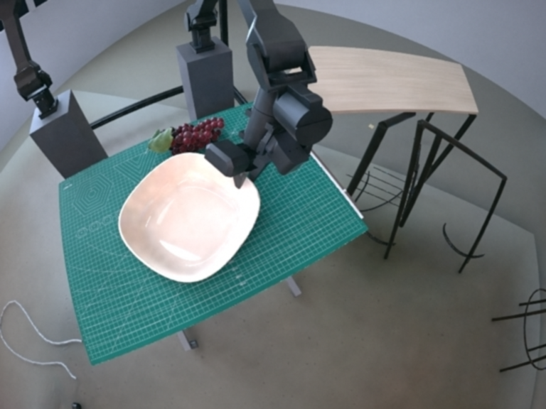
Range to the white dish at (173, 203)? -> About 0.499 meters from the camera.
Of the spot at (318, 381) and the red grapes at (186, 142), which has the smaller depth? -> Going with the red grapes at (186, 142).
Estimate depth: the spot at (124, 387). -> The depth is 0.840 meters.
